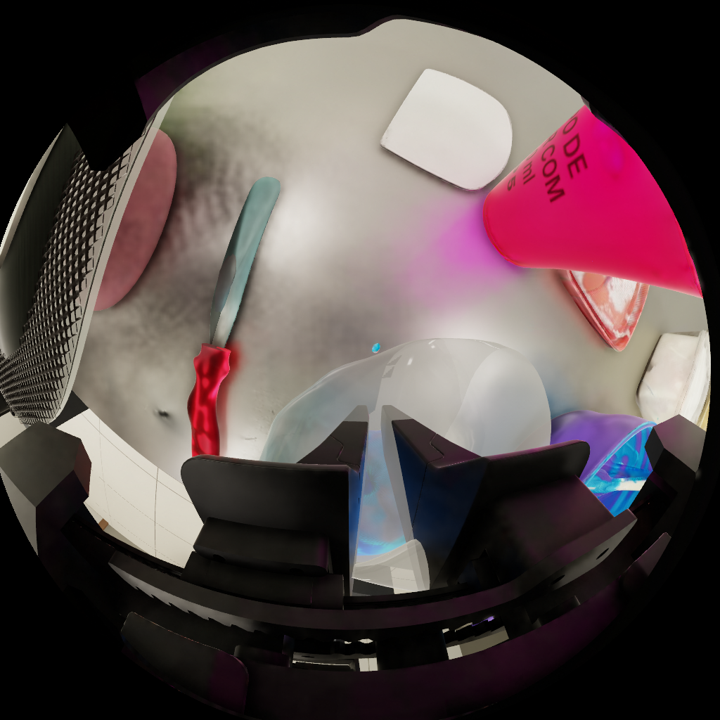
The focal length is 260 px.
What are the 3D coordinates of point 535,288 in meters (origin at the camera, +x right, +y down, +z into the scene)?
(0.124, -0.051, 0.150)

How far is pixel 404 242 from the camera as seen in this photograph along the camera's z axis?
0.141 metres

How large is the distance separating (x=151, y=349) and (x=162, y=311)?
0.031 m

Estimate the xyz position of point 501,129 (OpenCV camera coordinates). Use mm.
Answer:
(104, -169, 117)

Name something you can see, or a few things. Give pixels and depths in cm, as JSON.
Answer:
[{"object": "black mesh disc", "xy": [79, 280], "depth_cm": 4.5}, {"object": "red handled spatula", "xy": [243, 245], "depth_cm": 13.4}, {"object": "white bowl scraper", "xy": [431, 130], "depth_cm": 11.9}]

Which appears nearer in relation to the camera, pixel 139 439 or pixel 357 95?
pixel 357 95

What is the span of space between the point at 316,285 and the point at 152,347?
0.432ft

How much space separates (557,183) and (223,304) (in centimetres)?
18.1

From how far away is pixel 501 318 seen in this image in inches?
6.09

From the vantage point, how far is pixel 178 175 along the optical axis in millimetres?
119

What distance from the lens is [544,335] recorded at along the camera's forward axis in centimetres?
15.9

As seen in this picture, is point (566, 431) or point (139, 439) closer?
point (566, 431)

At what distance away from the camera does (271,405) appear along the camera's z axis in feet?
0.531

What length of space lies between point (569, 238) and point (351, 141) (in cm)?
13.6

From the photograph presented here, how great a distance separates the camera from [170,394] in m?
0.157

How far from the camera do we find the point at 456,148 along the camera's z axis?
12.2cm

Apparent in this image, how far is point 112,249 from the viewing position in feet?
0.361

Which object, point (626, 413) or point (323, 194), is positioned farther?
point (626, 413)
